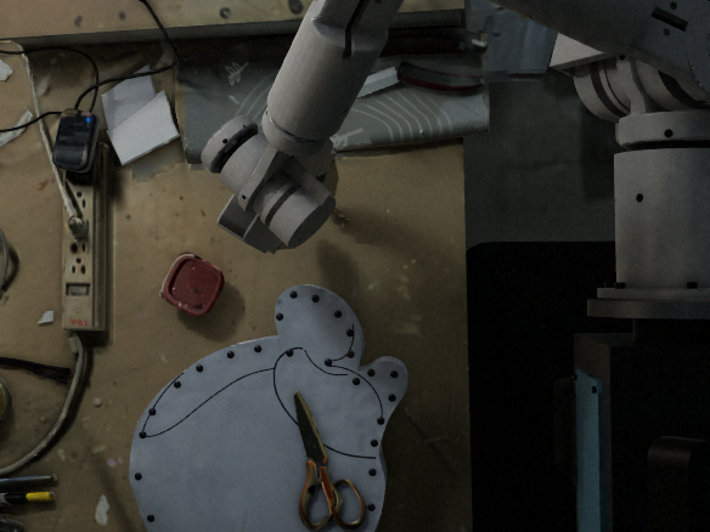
How wide do my fingers need to spread to hold the black charger plug seen at (71, 142) (feet)? Leave out the unit.
0.2

what depth is the black charger plug seen at (71, 142) at
(Unit: feet) Leave out the unit.
6.0

Work out how far the pale lobed disc seen at (234, 521) is from the camera's viewpoint. (Unit: feet) Leave out the unit.
5.7

What's your best estimate of how long the black charger plug seen at (71, 142) is (feet)? Leave out the unit.
0.3

What distance separates the pale lobed disc seen at (234, 521) from the black charger plug seen at (71, 142) (feet)? Leave out the unit.
1.8

